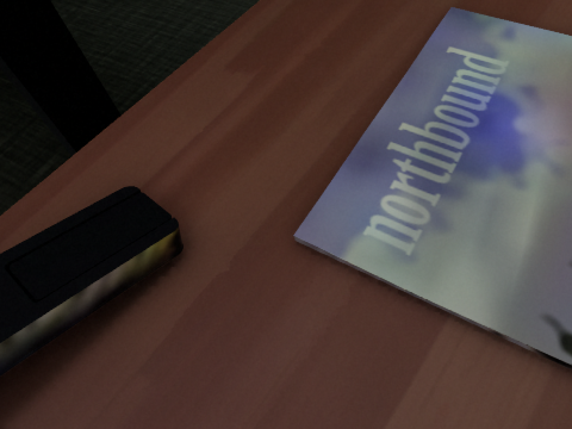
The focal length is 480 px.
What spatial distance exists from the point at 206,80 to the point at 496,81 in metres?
0.179

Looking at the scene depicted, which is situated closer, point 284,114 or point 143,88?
point 284,114

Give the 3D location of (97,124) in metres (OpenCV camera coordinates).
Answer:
(-0.227, -0.109, 0.596)

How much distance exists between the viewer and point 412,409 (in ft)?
0.606

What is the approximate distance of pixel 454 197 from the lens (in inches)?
9.01

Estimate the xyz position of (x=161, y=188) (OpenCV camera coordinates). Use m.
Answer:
(-0.068, -0.014, 0.270)

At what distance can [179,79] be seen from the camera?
0.321 m

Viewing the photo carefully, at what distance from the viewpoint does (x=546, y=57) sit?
27.2 centimetres

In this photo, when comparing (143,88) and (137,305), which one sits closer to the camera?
(137,305)

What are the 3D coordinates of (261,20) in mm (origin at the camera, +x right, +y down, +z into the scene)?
(-17, -138, 344)

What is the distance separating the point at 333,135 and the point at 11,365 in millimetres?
186

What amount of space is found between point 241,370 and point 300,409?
3.1cm

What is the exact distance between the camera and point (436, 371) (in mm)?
191

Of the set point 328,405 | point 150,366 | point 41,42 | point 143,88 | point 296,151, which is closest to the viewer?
point 328,405

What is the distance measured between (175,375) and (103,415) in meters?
0.032

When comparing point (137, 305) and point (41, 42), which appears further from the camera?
point (41, 42)

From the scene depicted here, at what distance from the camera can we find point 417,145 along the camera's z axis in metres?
0.250

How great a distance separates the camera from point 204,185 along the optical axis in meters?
0.266

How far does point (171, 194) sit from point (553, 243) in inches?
7.61

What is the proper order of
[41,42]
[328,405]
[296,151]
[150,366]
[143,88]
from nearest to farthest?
[328,405] → [150,366] → [296,151] → [41,42] → [143,88]

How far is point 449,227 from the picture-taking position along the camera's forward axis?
22.0 cm

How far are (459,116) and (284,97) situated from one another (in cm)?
10.5

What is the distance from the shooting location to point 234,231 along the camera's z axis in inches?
9.68
